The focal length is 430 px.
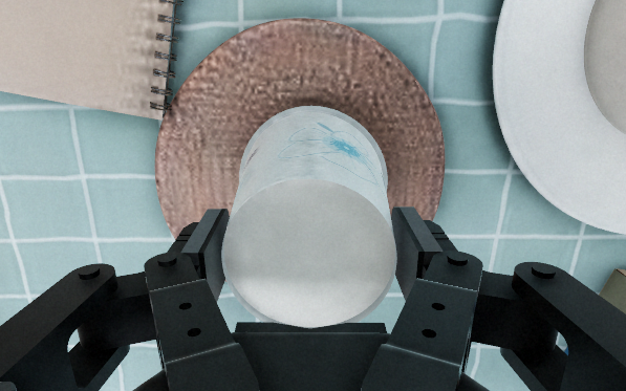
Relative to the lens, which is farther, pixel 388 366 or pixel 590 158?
pixel 590 158

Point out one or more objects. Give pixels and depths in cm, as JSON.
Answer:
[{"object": "white plate", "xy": [540, 110], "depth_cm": 22.3}, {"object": "white paper cup", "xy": [311, 225], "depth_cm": 13.7}]

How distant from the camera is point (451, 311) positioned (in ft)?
0.272

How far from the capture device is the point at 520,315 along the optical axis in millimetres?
105

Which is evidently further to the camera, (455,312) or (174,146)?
(174,146)

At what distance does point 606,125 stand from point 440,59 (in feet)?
0.304

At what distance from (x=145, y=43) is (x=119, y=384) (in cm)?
22.4

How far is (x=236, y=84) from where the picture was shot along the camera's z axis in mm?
219

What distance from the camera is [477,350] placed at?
283mm

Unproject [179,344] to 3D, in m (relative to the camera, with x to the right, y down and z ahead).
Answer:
(-0.023, 0.026, 0.073)

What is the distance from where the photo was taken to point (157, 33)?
208mm

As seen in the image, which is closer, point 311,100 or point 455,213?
point 311,100

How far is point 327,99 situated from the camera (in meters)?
0.221

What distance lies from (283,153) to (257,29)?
3.51 inches

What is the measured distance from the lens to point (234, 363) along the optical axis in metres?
0.066

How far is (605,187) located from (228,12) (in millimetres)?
214

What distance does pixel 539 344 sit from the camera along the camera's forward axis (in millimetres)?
106

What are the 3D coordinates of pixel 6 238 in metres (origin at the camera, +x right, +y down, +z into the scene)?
(-0.183, 0.026, 0.248)
